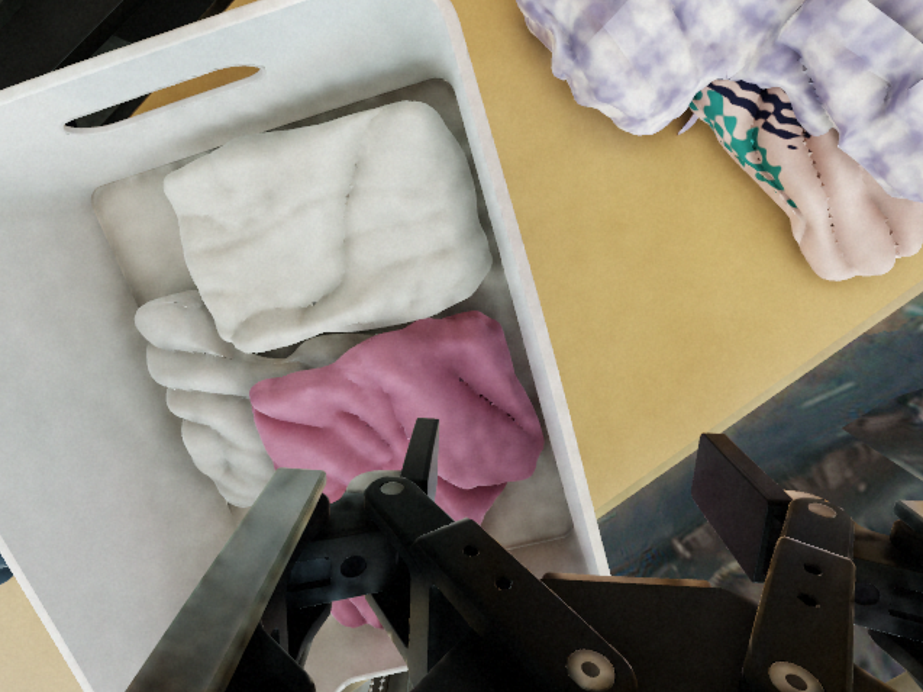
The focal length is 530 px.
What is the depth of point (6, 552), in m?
0.263
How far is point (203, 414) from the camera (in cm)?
35.9
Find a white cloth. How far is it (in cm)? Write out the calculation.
Location: (380, 216)
Edge pixels: (185, 259), (476, 196)
Apparent size = √((476 − 185)² + (259 − 196)²) = 298 px
Actual size ≈ 17.8 cm
Depth = focal length × actual size / apparent size = 530 × 17.8 / 298 = 31.7 cm
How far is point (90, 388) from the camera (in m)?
0.332
